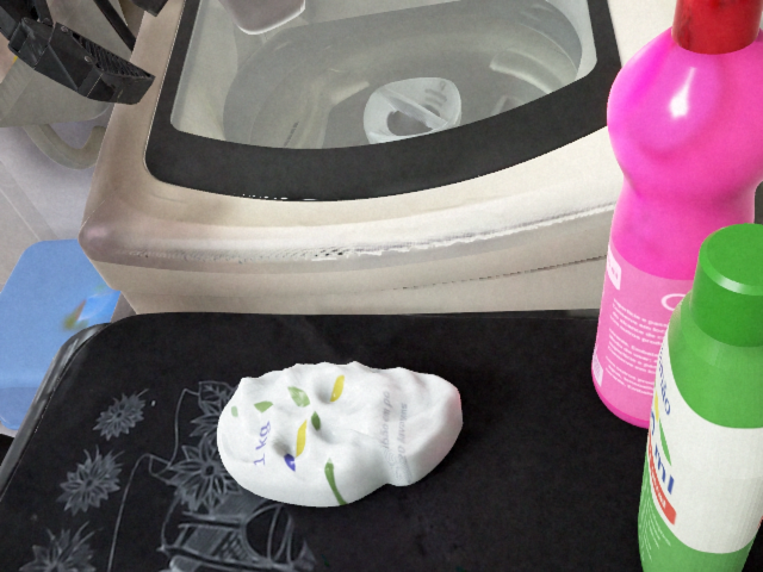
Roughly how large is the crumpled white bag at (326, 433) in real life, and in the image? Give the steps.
True size ≈ 13.8 cm
Endpoints: (217, 438), (461, 429)
Size in pixels = √((461 - 217)² + (438 - 429)²) = 244 px
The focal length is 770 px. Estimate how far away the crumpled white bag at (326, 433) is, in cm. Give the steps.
Distance = focal length × true size / size in pixels = 770 × 13.8 / 244 = 43.5 cm
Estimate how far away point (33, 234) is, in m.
1.789
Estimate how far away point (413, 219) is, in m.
0.666
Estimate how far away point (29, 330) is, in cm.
156.8
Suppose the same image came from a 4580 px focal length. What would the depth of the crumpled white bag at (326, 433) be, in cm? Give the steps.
Distance = focal length × true size / size in pixels = 4580 × 13.8 / 244 = 259.0 cm
